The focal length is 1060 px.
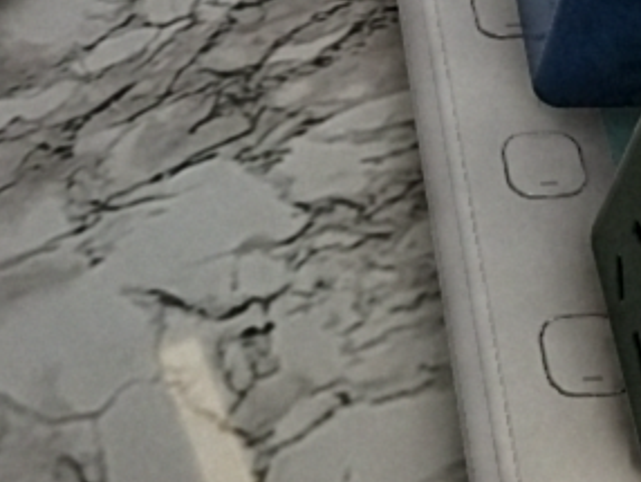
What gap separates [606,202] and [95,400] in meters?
0.110

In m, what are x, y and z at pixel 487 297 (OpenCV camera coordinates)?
(0.031, 0.010, 0.198)

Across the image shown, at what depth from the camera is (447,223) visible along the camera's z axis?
221 mm

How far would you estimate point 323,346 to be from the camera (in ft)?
0.743

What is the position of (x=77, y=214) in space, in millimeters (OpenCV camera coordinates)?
(-57, -6, 244)

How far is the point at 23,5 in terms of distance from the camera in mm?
278

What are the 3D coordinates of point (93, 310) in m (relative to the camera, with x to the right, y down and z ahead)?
(-0.050, 0.015, 0.231)

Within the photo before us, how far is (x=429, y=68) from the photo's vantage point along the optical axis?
0.762 feet

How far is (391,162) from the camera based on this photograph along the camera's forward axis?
0.825 ft

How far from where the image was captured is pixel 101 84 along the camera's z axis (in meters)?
0.264

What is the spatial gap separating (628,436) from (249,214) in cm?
10.0

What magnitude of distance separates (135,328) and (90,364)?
12 mm

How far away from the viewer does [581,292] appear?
0.198 metres

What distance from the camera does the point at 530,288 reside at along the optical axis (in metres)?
0.199

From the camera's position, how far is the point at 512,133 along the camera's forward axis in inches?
8.57
